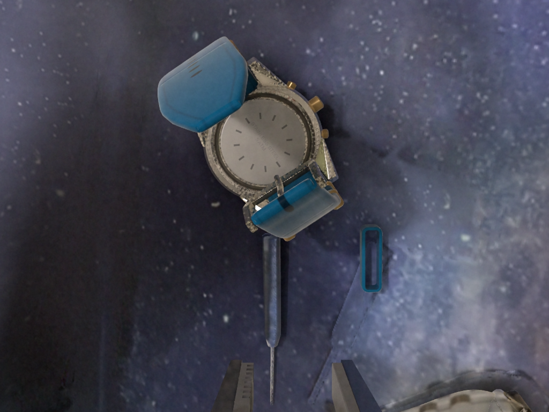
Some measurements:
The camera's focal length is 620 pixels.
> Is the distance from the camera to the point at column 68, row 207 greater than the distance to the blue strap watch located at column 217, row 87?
Yes.
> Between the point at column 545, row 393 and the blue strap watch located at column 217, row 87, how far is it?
24.5 centimeters.
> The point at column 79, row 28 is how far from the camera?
27.8 centimeters.
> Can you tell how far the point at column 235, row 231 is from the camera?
29.1 centimeters.
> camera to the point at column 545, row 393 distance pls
30.2 centimeters.
